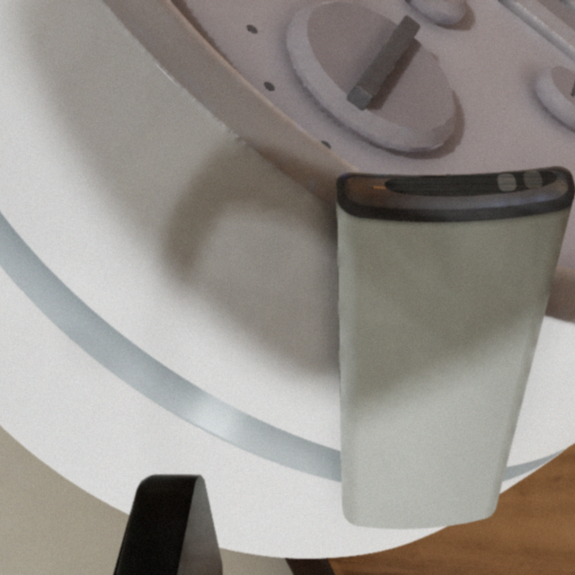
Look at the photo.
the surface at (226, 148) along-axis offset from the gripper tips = 4.6cm
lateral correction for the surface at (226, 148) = 3.1cm left
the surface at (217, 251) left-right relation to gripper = left
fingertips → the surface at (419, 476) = 5.8cm
